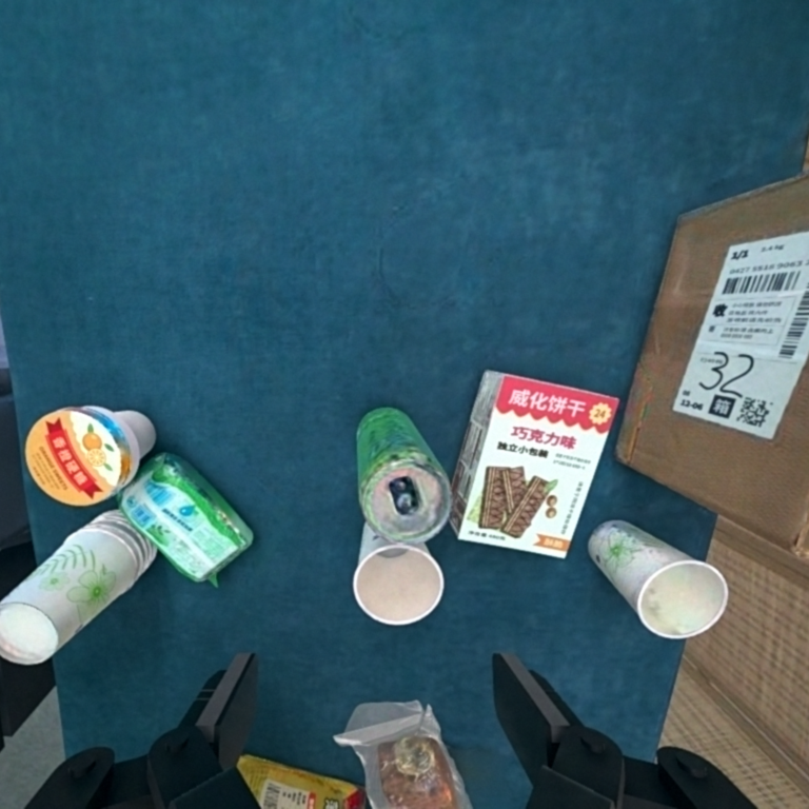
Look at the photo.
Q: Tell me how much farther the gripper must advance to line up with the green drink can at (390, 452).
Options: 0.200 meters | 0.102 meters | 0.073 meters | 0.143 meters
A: 0.073 meters
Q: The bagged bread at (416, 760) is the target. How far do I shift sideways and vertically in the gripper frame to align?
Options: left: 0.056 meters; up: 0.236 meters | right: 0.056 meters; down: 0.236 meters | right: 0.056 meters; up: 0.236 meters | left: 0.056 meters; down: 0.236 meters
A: right: 0.056 meters; down: 0.236 meters
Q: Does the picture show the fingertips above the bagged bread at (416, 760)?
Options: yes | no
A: yes
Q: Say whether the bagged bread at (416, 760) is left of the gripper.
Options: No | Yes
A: No
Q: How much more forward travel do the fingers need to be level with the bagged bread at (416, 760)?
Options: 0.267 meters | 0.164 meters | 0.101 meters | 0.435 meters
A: 0.267 meters
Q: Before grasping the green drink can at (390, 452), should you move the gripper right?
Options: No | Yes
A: Yes
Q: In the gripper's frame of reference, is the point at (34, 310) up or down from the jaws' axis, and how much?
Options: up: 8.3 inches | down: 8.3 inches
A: up: 8.3 inches
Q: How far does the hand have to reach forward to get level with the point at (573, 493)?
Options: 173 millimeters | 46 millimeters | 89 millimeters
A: 173 millimeters
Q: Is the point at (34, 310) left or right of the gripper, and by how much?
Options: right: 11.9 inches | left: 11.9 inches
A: left: 11.9 inches
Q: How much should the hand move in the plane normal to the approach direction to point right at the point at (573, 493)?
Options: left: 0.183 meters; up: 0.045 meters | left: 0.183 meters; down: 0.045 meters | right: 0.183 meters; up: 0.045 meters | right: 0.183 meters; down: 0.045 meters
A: right: 0.183 meters; up: 0.045 meters
